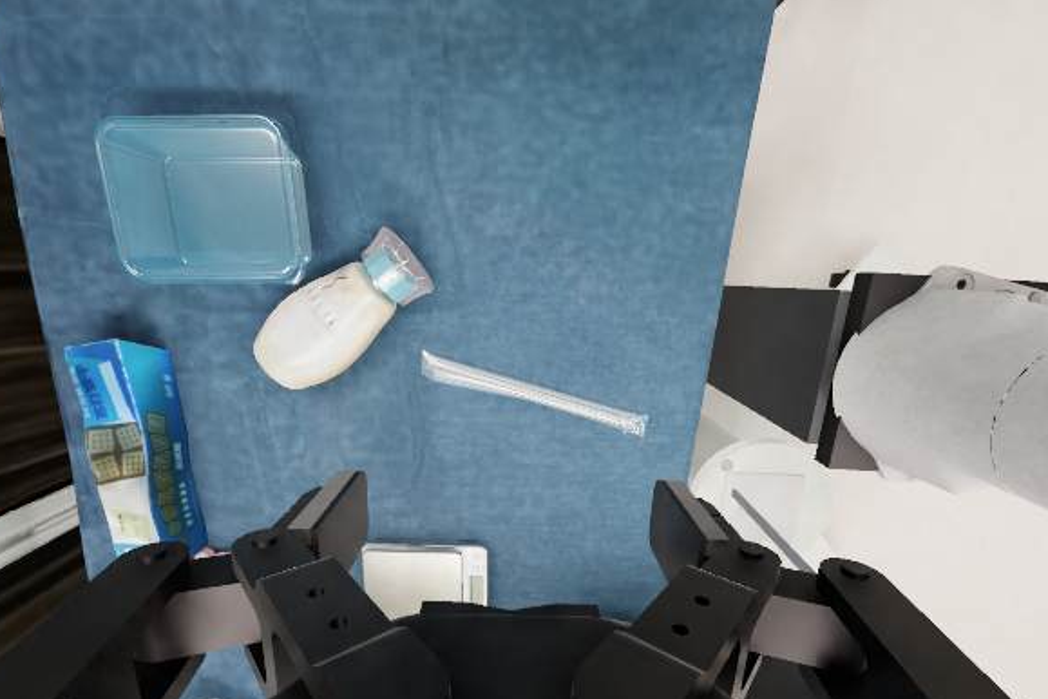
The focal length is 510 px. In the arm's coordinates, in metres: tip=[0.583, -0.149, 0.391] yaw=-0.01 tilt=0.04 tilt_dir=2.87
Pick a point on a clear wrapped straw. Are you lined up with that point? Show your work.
Clear wrapped straw: pixel (453, 368)
Spot straight below the gripper: (525, 352)
Error right in the image: about -0.063 m
Error up in the image: about -0.016 m
Image right, in the arm's axes = (cos(yaw), sin(yaw)) = (cos(-0.01), sin(-0.01)) = (1.000, -0.010)
Image up, in the arm's axes = (-sin(yaw), cos(yaw)) = (0.010, 1.000)
Move = error right * image right + error up * image up = -0.063 * (1.000, -0.010) + (-0.016) * (0.010, 1.000) = (-0.063, -0.015) m
Target = tip + move = (0.583, -0.149) + (-0.063, -0.015) = (0.520, -0.164) m
Distance to move = sqrt((-0.063)^2 + (-0.015)^2) = 0.065 m
Lined up (within 0.02 m)? 0.065 >= 0.02, so no
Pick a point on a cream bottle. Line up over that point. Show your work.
Cream bottle: pixel (333, 339)
Spot straight below the gripper: (525, 352)
Error right in the image: about -0.153 m
Error up in the image: about 0.010 m
Image right, in the arm's axes = (cos(yaw), sin(yaw)) = (cos(-0.01), sin(-0.01)) = (1.000, -0.010)
Image up, in the arm's axes = (-sin(yaw), cos(yaw)) = (0.010, 1.000)
Move = error right * image right + error up * image up = -0.153 * (1.000, -0.010) + 0.010 * (0.010, 1.000) = (-0.153, 0.012) m
Target = tip + move = (0.583, -0.149) + (-0.153, 0.012) = (0.430, -0.137) m
Distance to move = sqrt((-0.153)^2 + 0.012^2) = 0.153 m
Lined up before moving (within 0.02 m)? 0.153 >= 0.02, so no
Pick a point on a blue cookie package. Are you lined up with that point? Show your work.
Blue cookie package: pixel (134, 440)
Spot straight below the gripper: (525, 352)
Error right in the image: about -0.331 m
Error up in the image: about -0.085 m
Image right, in the arm's axes = (cos(yaw), sin(yaw)) = (cos(-0.01), sin(-0.01)) = (1.000, -0.010)
Image up, in the arm's axes = (-sin(yaw), cos(yaw)) = (0.010, 1.000)
Move = error right * image right + error up * image up = -0.331 * (1.000, -0.010) + (-0.085) * (0.010, 1.000) = (-0.332, -0.082) m
Target = tip + move = (0.583, -0.149) + (-0.332, -0.082) = (0.251, -0.231) m
Distance to move = sqrt((-0.332)^2 + (-0.082)^2) = 0.342 m
Lined up (within 0.02 m)? 0.342 >= 0.02, so no
